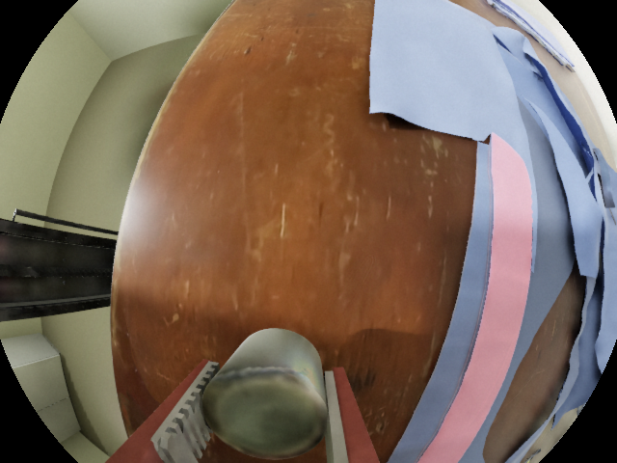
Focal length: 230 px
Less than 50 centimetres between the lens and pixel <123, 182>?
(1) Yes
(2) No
(2) No
